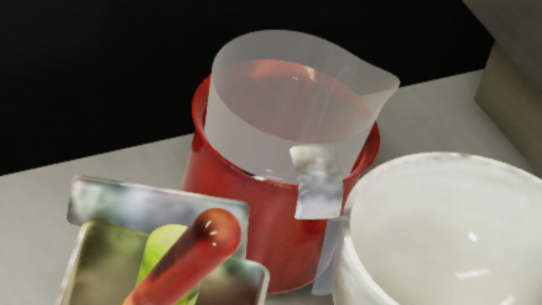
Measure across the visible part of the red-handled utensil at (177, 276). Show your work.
True size ~ 1.7 cm
Edges: (160, 259), (191, 290)
Size in pixels = sqrt((191 - 160)**2 + (290 - 259)**2) = 44 px
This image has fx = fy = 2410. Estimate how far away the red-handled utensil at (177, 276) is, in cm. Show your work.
Depth = focal length * true size / size in pixels = 2410 * 1.7 / 44 = 93.1 cm
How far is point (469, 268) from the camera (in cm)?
115.4
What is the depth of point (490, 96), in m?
1.26
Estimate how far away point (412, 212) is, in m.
1.14
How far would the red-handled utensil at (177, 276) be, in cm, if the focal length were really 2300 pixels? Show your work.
Depth = focal length * true size / size in pixels = 2300 * 1.7 / 44 = 88.9 cm
